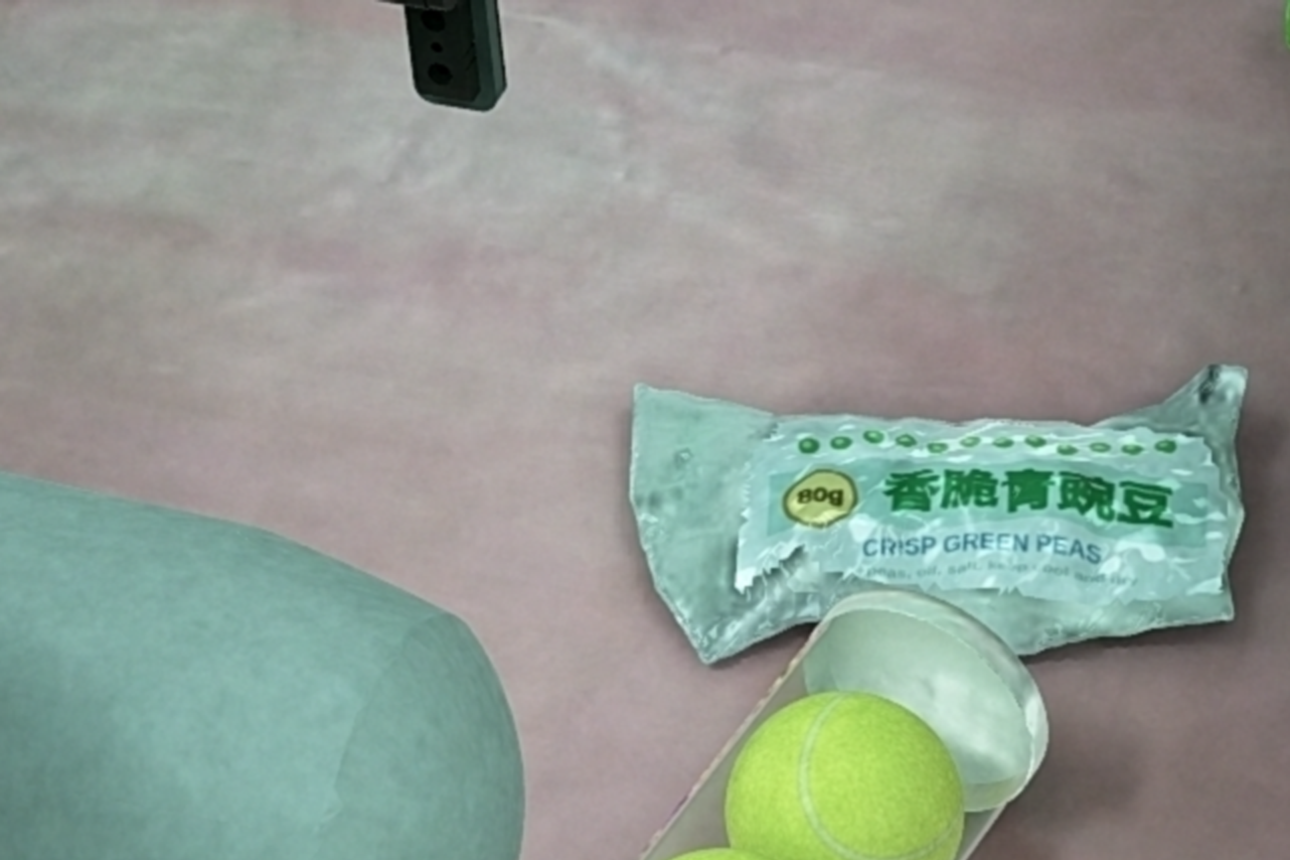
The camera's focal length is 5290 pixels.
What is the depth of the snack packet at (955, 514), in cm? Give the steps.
Actual size ~ 18.1 cm
Edges: (638, 524), (1243, 505)
Size in pixels = sqrt((1243 - 638)**2 + (524 - 505)**2) = 605 px
Distance = focal length * actual size / size in pixels = 5290 * 18.1 / 605 = 158.3 cm
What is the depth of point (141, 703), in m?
1.02
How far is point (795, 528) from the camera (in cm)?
156.4
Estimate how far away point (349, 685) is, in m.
1.02
